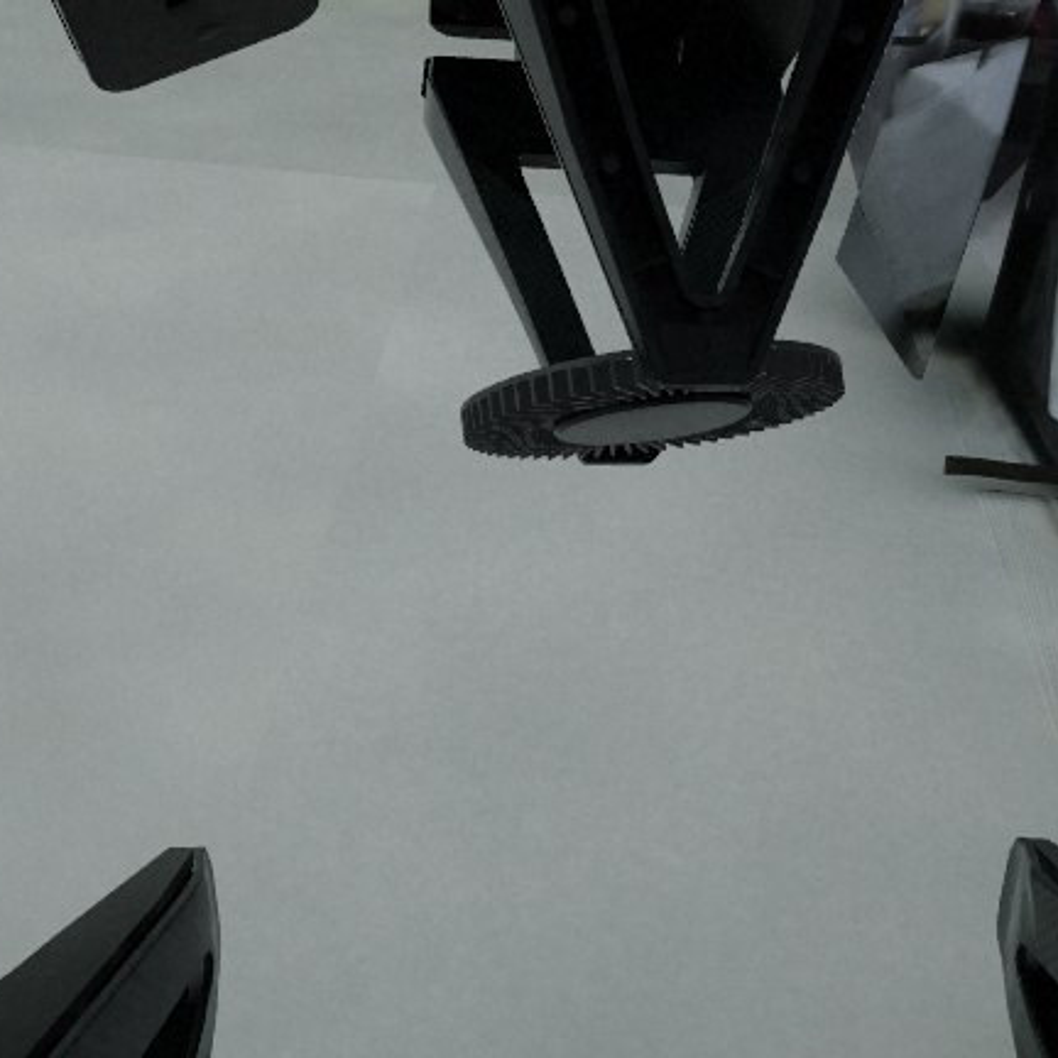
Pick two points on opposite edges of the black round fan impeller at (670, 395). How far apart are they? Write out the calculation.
Physical size ≈ 5.6 cm
Edges: (463, 425), (842, 371)
Size in pixels = √((842 - 463)² + (425 - 371)²) = 383 px
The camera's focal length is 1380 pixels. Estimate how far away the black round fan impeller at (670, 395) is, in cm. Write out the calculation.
Depth = focal length · physical size / size in pixels = 1380 · 5.6 / 383 = 20.2 cm
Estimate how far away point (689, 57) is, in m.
0.255
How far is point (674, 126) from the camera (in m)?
0.255
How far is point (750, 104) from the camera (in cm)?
25.8
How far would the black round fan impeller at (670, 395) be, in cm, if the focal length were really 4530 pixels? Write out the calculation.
Depth = focal length · physical size / size in pixels = 4530 · 5.6 / 383 = 66.2 cm
